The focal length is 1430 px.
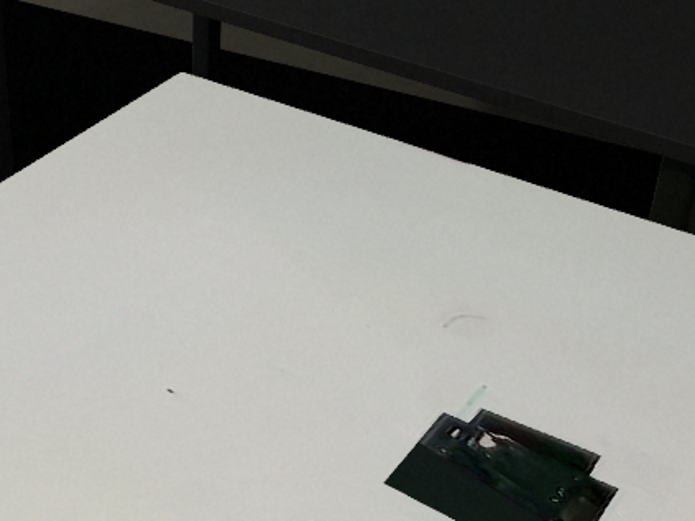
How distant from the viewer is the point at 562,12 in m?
1.927

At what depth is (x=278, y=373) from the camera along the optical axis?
4.008ft

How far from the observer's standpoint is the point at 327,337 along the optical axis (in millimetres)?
1271

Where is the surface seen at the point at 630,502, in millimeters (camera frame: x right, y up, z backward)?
(214, -185, -1121)

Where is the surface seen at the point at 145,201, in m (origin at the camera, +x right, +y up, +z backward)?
(-0.206, 0.061, -1.446)

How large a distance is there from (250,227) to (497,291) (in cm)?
25.0

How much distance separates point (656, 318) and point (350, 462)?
356mm

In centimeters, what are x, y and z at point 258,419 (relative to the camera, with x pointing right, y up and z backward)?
(-7.3, -13.1, -116.8)

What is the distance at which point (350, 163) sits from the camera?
1539 millimetres

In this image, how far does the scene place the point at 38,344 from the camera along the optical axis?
48.46 inches

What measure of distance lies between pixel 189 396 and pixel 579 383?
0.331 m

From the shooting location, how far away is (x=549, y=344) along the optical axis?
4.224 feet

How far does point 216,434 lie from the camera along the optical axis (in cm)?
114.8

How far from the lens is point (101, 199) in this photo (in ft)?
4.735

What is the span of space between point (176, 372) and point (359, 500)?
0.212m

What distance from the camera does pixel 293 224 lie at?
4.684 feet

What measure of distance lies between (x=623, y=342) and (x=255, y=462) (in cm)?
36.9
